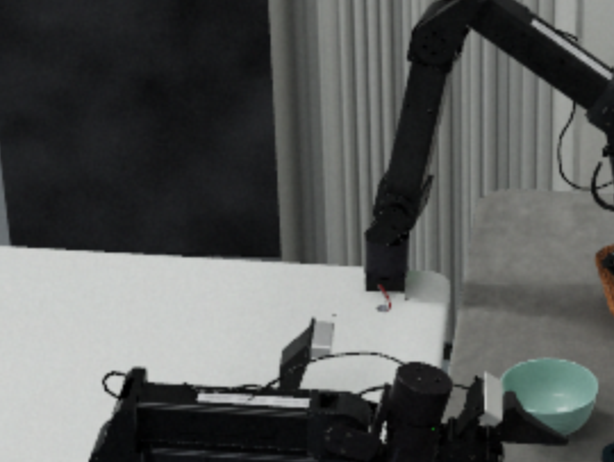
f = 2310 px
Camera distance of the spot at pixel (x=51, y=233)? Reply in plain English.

The spot at pixel (x=51, y=233) sits about 474 cm away.

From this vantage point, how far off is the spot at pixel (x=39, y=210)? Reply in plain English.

Close to 472 cm.

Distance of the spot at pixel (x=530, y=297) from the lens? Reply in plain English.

310 cm.

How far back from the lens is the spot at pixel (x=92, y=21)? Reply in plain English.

449 cm, roughly.

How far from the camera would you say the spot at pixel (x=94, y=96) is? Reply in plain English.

457 cm, roughly.

